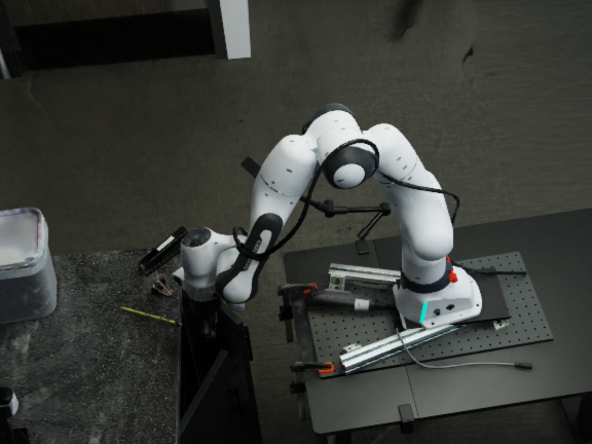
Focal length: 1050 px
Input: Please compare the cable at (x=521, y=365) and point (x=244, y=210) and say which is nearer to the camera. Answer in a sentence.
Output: Between the cable at (x=521, y=365) and point (x=244, y=210), the lens is nearest to the cable at (x=521, y=365).
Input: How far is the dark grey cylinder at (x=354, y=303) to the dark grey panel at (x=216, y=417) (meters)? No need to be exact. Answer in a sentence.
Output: The distance of the dark grey cylinder at (x=354, y=303) from the dark grey panel at (x=216, y=417) is about 0.5 metres.
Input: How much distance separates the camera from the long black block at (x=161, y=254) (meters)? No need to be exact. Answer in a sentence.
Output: Seen from the camera, the long black block at (x=161, y=254) lies at a depth of 2.9 metres.
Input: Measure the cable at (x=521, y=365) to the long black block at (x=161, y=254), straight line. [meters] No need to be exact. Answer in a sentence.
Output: The distance separating the cable at (x=521, y=365) and the long black block at (x=161, y=254) is roughly 1.0 metres.
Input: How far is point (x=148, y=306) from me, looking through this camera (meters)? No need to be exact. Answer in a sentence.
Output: Measured from the camera, point (x=148, y=306) is 2.8 metres away.
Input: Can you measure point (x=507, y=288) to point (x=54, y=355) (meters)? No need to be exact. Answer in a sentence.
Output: Measured in 3D, the distance from point (x=507, y=288) to point (x=54, y=355) is 1.2 metres.
